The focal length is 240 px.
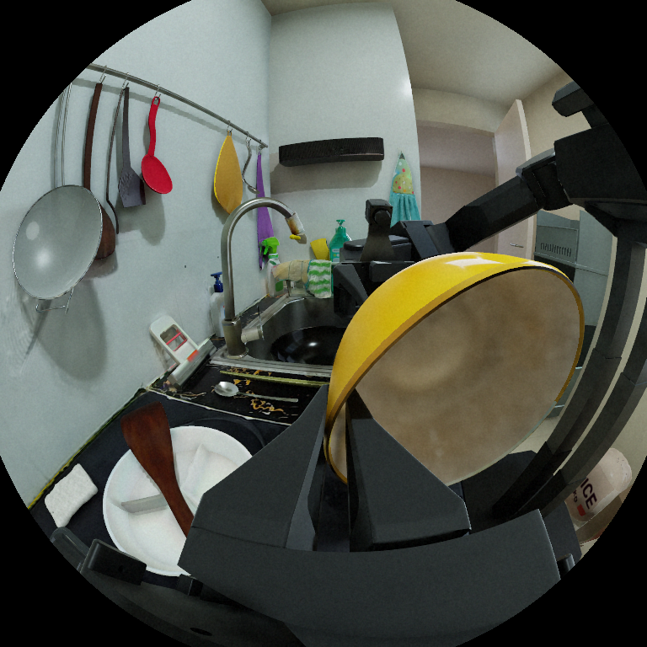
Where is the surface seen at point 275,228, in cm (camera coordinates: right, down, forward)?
(-21.2, -41.4, 98.2)

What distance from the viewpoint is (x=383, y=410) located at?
0.477ft

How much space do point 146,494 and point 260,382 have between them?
0.921 feet

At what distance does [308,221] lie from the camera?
0.945 metres

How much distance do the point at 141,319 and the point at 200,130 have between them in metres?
0.509

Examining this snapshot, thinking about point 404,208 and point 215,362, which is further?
point 404,208

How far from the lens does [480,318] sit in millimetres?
128

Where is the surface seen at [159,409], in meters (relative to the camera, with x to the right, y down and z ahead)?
(-0.231, 0.121, 0.270)

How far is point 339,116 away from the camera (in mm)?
735

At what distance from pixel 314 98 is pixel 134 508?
1312 millimetres

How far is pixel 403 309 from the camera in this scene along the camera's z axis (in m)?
0.064

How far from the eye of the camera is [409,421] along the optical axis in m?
0.147

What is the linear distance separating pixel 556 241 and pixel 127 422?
1.698 m

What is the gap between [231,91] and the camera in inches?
19.27

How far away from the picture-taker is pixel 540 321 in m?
0.091

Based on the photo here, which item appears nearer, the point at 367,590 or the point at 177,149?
the point at 367,590

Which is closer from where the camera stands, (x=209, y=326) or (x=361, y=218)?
(x=209, y=326)
